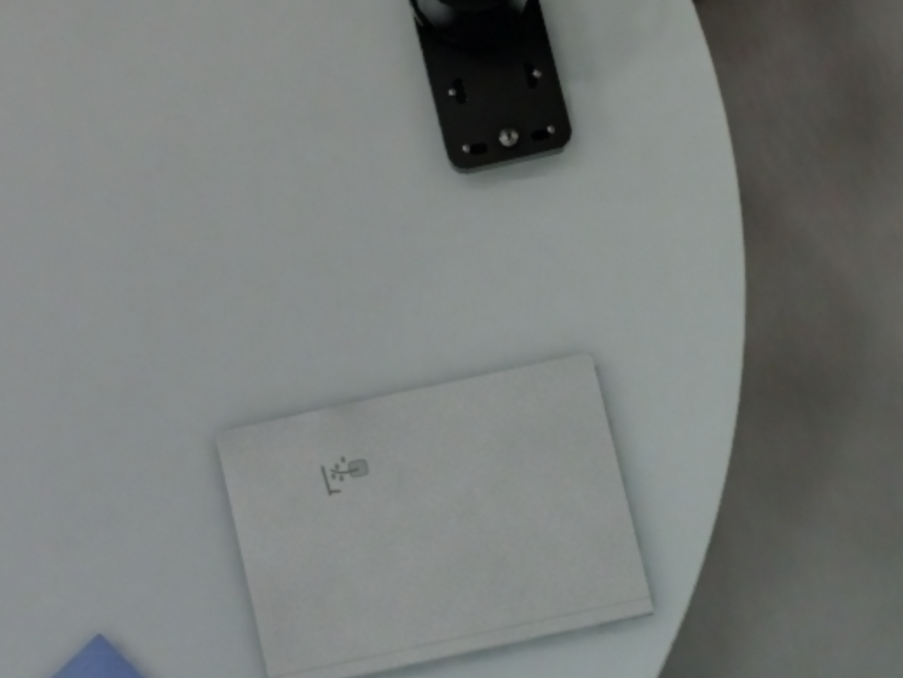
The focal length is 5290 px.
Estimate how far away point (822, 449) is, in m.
3.623
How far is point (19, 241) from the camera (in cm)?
294.6
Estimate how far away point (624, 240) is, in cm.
292.0
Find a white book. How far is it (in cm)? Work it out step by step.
Position in the image: (465, 534)
Opposite edges: (244, 564), (622, 483)
Size in pixels = sqrt((622 - 244)**2 + (564 - 483)**2) = 387 px
True size ~ 20.9 cm
Depth = focal length * true size / size in pixels = 5290 * 20.9 / 387 = 285.7 cm
